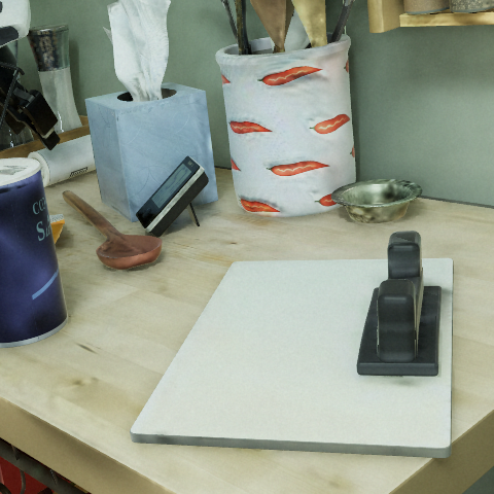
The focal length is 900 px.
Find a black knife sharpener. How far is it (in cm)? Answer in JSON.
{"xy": [400, 306], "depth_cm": 59.0}
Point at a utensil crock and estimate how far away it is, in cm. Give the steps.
Location: (297, 178)
Endpoints: (283, 52), (294, 216)
Apparent size = √((294 − 283)² + (216 − 52)²) = 164 px
True size ≈ 17.5 cm
Depth = focal length × true size ÷ apparent size = 900 × 17.5 ÷ 164 = 96.0 cm
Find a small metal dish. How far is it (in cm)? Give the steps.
Location: (387, 192)
Endpoints: (333, 201), (409, 201)
Apparent size = 409 − 333 = 76 px
True size ≈ 7.6 cm
Depth = focal length × true size ÷ apparent size = 900 × 7.6 ÷ 76 = 90.0 cm
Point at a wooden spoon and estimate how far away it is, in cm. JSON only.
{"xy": [125, 250], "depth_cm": 92.6}
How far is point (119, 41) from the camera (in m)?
1.061
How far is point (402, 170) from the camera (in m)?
0.995
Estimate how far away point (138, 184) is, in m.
1.023
